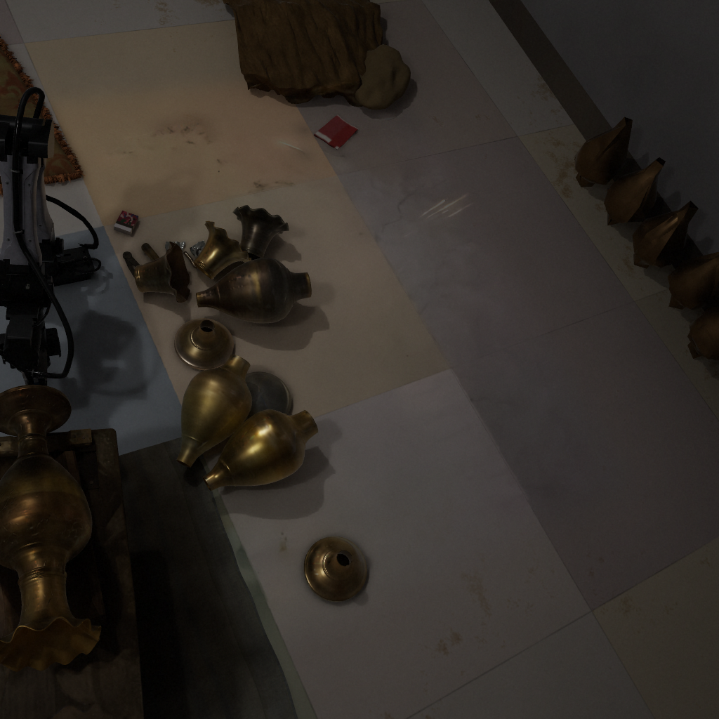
Question: i need the depth for the spot at pixel (209, 419)
Answer: About 1.48 m.

Question: how far away is the spot at pixel (166, 321) from the camera in this shot
Answer: The spot at pixel (166, 321) sits about 1.68 m away.

Question: Judging from the image, how far is the spot at pixel (311, 248) from the large gold brass vase at (34, 513)?
Answer: About 1.02 m, straight-line.

